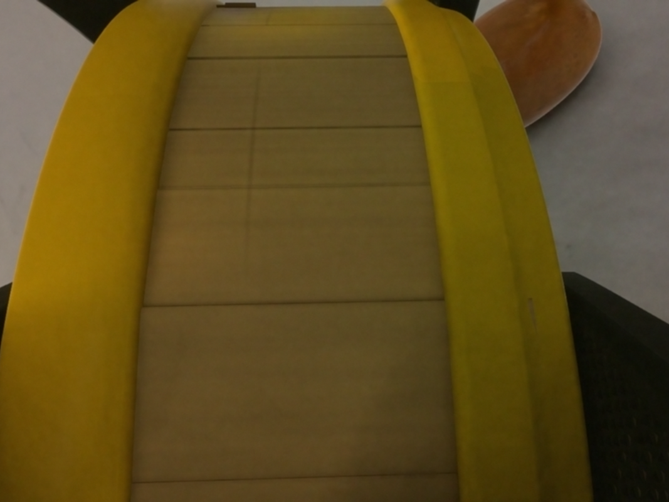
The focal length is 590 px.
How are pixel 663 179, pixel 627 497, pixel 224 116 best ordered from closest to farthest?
pixel 627 497
pixel 224 116
pixel 663 179

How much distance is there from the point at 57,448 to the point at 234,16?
83mm

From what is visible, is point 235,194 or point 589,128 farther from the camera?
point 589,128

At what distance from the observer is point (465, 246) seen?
70 mm

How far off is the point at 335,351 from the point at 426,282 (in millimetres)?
14

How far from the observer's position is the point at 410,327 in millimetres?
68

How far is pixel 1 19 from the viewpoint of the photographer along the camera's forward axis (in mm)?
376

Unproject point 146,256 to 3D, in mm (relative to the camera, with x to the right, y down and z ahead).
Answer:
(-23, 1, 70)

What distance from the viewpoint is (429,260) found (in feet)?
0.234

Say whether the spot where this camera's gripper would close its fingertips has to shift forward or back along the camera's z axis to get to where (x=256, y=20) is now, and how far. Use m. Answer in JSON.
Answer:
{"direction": "forward", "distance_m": 0.019}

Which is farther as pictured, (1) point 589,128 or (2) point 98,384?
(1) point 589,128

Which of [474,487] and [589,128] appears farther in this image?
[589,128]

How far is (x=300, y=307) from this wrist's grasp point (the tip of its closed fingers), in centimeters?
2.1

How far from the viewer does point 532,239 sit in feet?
0.239

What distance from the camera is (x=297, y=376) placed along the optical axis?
6.6 cm

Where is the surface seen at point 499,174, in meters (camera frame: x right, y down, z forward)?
(0.022, -0.010, 0.076)

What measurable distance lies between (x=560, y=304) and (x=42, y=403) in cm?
5.9

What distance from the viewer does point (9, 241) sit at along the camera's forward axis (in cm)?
39.0

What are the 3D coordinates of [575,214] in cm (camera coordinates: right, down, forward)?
(10.5, -1.6, 25.4)

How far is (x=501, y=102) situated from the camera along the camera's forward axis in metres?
0.086

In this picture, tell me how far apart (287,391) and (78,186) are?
0.119 ft

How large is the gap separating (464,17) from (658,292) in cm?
14.1

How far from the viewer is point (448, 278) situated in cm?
6.9

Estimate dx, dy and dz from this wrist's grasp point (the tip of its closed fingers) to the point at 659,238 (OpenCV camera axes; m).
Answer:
(0.124, -0.016, 0.126)

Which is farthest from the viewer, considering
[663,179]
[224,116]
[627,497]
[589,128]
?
[589,128]

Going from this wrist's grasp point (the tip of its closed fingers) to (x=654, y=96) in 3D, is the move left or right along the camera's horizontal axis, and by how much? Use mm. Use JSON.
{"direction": "right", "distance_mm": 141}

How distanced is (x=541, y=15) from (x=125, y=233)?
0.246 meters
